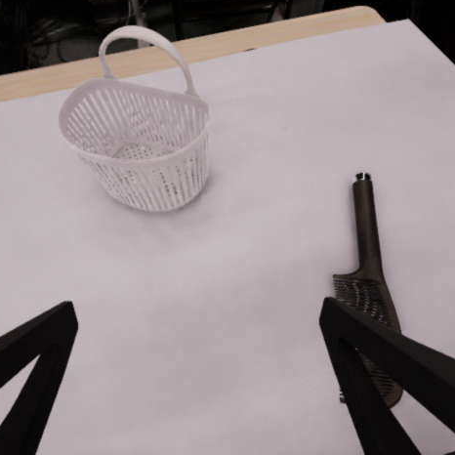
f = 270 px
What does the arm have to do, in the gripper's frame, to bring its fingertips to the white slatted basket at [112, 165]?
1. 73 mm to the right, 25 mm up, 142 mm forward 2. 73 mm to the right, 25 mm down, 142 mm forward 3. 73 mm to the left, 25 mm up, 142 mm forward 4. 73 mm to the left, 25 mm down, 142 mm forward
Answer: 3
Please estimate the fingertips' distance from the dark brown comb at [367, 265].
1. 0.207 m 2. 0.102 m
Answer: 1
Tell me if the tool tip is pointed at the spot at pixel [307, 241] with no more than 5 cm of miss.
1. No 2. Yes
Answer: 1
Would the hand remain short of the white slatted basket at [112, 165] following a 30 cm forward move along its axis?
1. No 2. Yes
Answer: 1
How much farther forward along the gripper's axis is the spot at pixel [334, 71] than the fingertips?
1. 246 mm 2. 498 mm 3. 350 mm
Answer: 3
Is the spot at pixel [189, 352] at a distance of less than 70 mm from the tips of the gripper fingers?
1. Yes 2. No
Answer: 2
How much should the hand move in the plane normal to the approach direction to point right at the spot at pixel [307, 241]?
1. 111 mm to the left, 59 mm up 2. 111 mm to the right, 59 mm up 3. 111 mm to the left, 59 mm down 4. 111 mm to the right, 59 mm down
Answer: 4
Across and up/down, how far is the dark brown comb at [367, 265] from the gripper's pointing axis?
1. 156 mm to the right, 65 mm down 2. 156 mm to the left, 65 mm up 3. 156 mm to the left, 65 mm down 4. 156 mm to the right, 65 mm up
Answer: 1
